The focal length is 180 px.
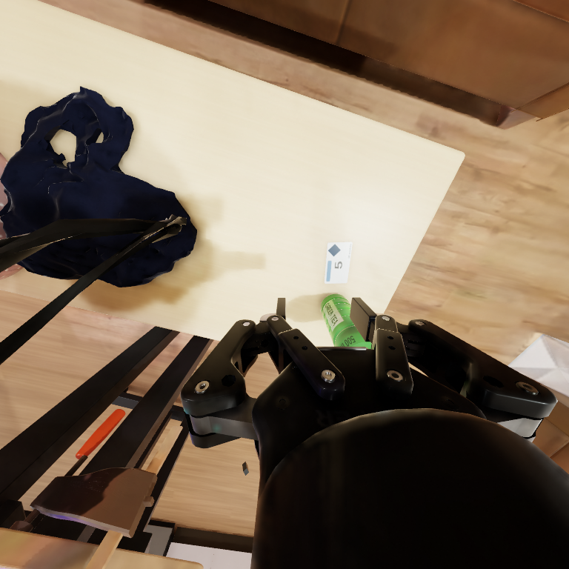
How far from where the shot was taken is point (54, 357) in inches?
40.25

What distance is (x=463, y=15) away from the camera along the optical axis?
0.380 meters

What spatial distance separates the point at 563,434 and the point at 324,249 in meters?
1.391

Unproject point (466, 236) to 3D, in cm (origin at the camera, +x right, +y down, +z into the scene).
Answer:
(78.5, -20.6, 77.3)

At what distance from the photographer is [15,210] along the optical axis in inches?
10.80

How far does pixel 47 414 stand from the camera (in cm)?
35.8

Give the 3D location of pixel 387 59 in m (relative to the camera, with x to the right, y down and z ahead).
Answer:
(0.294, -0.641, 0.511)

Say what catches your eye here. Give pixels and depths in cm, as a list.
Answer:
- white card (340, 252): 35.9 cm

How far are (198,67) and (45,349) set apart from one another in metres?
1.573

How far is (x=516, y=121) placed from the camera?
1.979ft

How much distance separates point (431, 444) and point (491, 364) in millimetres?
83

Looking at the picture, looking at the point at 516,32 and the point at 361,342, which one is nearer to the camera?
the point at 361,342

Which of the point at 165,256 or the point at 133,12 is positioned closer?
the point at 165,256

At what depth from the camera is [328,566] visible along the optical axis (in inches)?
0.96

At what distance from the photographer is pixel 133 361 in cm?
51.3

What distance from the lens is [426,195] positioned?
0.325 meters

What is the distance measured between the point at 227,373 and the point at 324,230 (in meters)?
0.323

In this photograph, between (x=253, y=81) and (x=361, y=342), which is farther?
(x=253, y=81)
